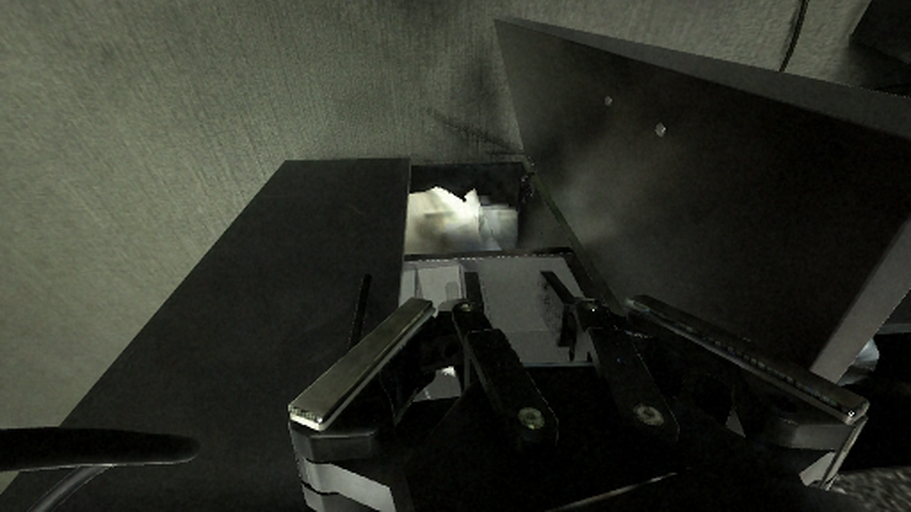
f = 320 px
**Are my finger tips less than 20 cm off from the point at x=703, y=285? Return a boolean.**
True

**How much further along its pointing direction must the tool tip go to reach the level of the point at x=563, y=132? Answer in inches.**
11.9 in

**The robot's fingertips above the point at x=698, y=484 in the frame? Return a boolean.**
True

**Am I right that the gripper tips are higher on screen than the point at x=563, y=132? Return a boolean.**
False

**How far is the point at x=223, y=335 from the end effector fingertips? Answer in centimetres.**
37.7 cm

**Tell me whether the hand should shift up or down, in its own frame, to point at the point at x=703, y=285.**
Down

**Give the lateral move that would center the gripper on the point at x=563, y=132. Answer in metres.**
0.122 m to the right

